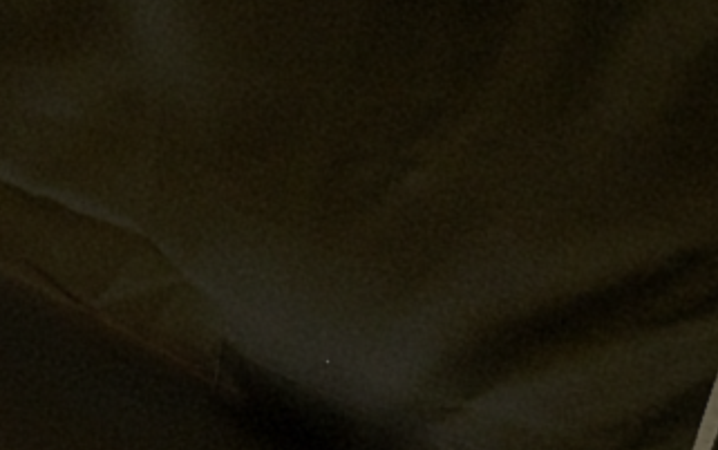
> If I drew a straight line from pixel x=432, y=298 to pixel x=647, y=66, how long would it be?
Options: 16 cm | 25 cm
25 cm
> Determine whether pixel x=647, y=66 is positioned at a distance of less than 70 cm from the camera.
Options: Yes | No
No
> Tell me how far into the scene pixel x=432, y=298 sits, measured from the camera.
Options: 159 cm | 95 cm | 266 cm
159 cm
